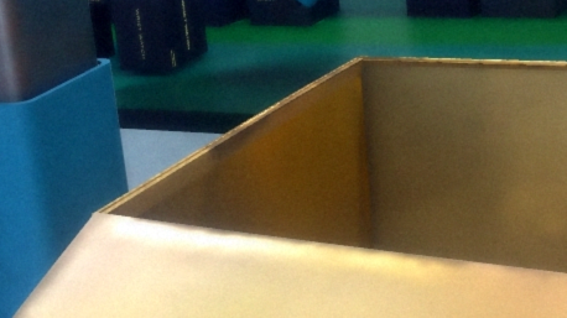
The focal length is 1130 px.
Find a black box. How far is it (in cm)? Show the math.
Position in the image: (161, 27)
Edges: (115, 31), (204, 20)
Apparent size = sqrt((204 - 115)^2 + (31 - 20)^2) = 90 px
Real size ≈ 11.5 cm
Depth = focal length * real size / apparent size = 1130 * 11.5 / 90 = 144.4 cm
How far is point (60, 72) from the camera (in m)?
0.977
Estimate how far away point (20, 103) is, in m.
0.931
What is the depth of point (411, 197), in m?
1.025
